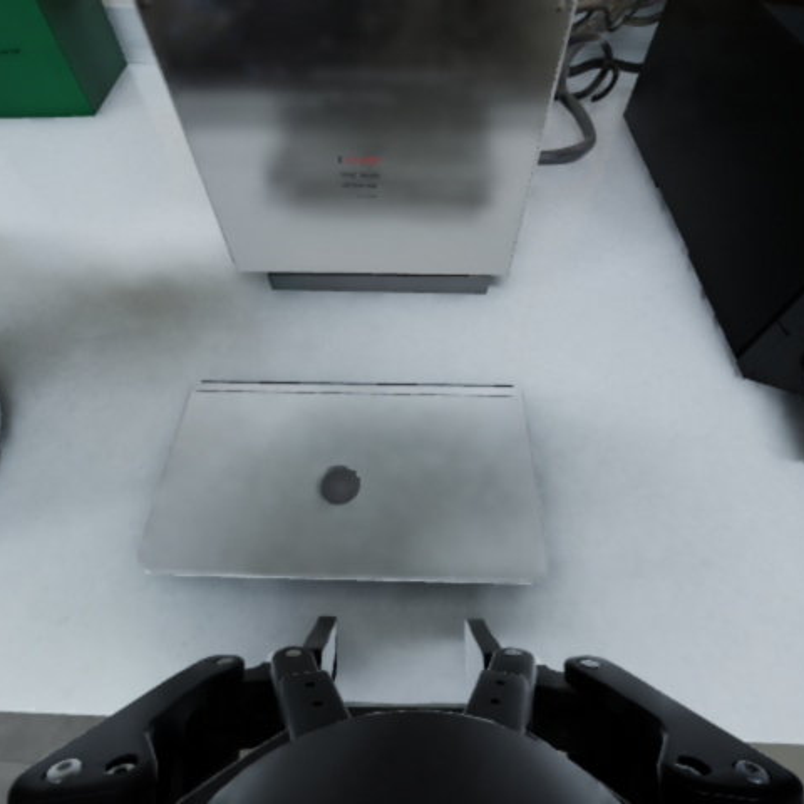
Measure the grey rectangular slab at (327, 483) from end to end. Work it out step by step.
Physical span ≈ 17.4 cm
Endpoints: (162, 481), (535, 487)
Span in the image = √((535 − 162)² + (487 − 481)²) = 373 px
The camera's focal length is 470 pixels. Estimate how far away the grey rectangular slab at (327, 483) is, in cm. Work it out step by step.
Depth = focal length × physical span / span in the image = 470 × 17.4 / 373 = 21.9 cm
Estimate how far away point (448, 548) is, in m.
0.200
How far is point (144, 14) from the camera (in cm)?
19.1
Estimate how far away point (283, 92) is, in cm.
21.4
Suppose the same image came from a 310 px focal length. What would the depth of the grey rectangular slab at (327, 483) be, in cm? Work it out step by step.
Depth = focal length × physical span / span in the image = 310 × 17.4 / 373 = 14.5 cm
